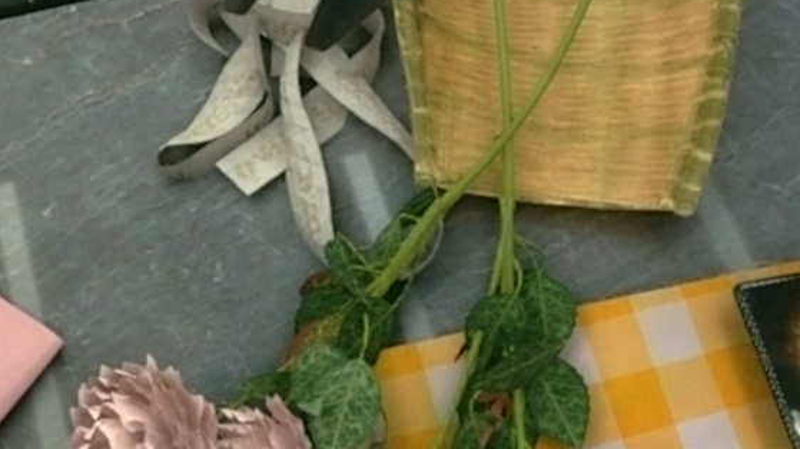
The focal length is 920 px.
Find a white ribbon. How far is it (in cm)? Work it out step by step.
Location: (244, 156)
Edge pixels: (189, 2), (399, 122)
Apparent size = sqrt((399 - 189)^2 + (122 - 2)^2) = 242 px
Physical size: about 13.1 cm
Depth = focal length * physical size / apparent size = 920 * 13.1 / 242 = 49.8 cm
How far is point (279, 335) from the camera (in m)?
0.446
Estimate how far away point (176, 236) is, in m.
0.466
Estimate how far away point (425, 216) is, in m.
0.436
